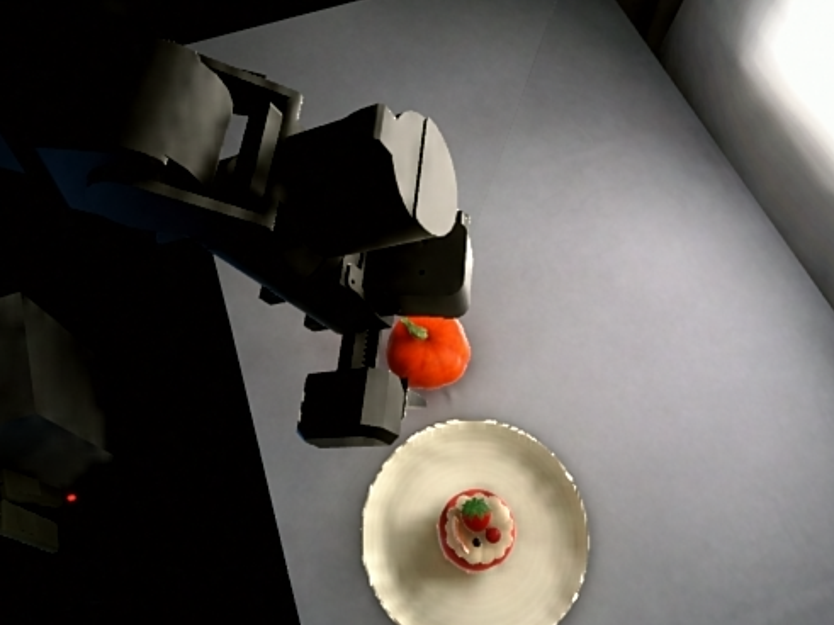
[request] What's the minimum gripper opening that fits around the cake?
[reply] approx. 65 mm
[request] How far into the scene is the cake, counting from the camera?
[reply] approx. 536 mm
